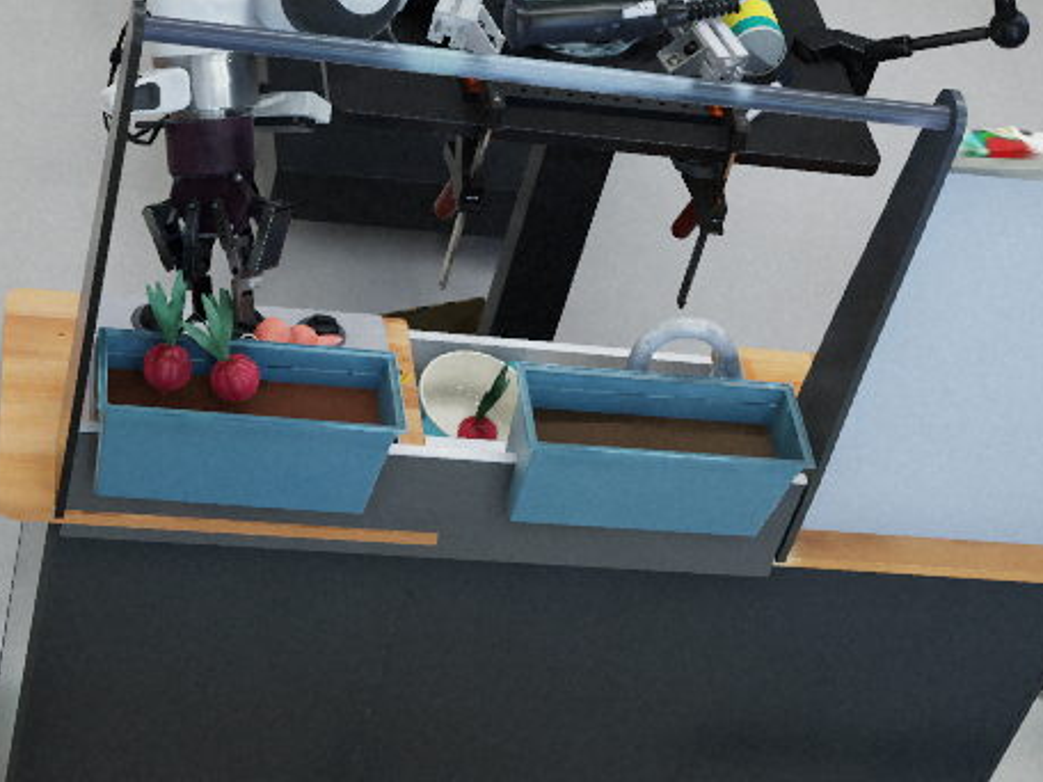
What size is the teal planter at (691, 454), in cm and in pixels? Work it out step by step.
Physical size ≈ 27.1 cm
Endpoints: (508, 440), (814, 465)
Apparent size = √((814 − 508)² + (465 − 440)²) = 307 px
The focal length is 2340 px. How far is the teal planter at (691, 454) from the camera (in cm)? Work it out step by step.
Distance from the camera = focal length × physical size / apparent size = 2340 × 27.1 / 307 = 206.6 cm
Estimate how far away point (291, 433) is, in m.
1.975
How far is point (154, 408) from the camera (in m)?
1.939
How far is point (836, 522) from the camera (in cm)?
224.0
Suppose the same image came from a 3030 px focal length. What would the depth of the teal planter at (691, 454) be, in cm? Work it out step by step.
Distance from the camera = focal length × physical size / apparent size = 3030 × 27.1 / 307 = 267.5 cm
